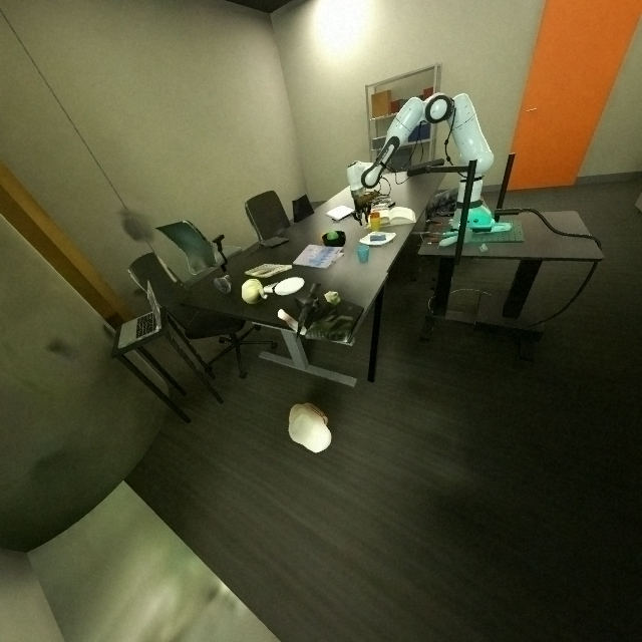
Which of these two is further from the camera: the open book at (403, 214), the black tray at (329, 319)?
[A] the black tray
[B] the open book
B

Quick one: depth of the silver laptop at (131, 334)?
[A] 0.61 m
[B] 0.91 m
[C] 0.41 m
[D] 1.36 m
D

what is distance of the spot at (288, 345) to the camera
[A] 1.07 m
[B] 1.74 m
B

